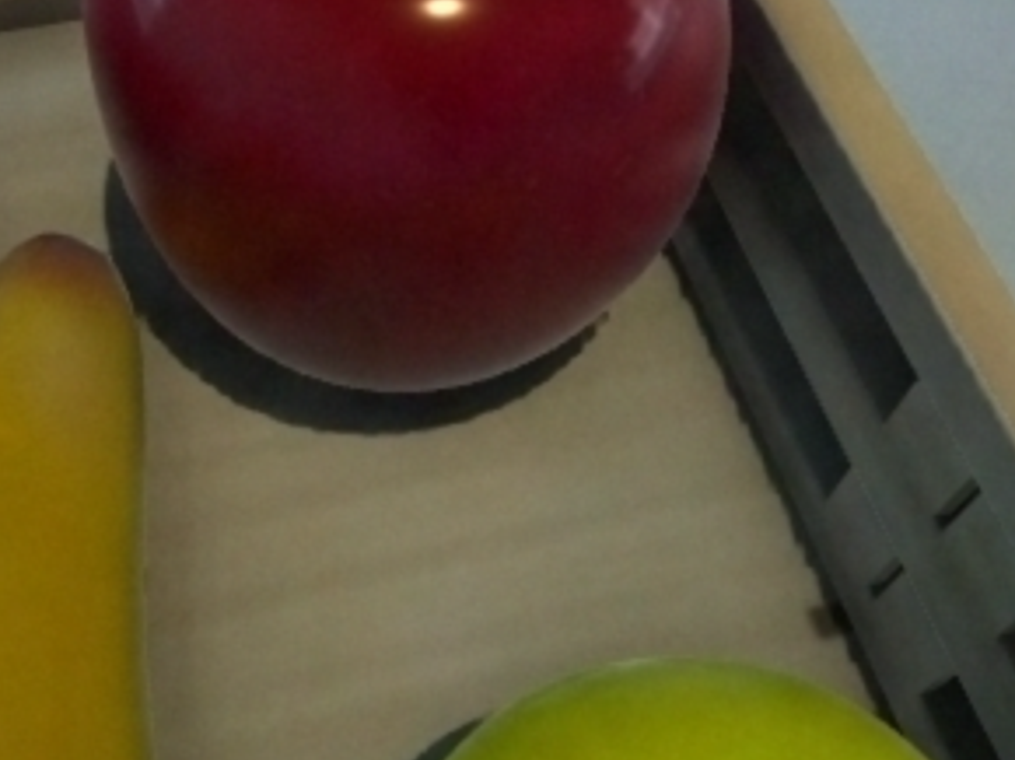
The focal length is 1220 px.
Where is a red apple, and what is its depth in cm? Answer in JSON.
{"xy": [425, 50], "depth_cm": 11.2}
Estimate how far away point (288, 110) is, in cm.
11.5
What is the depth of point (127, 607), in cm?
13.0
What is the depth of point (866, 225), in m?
0.134
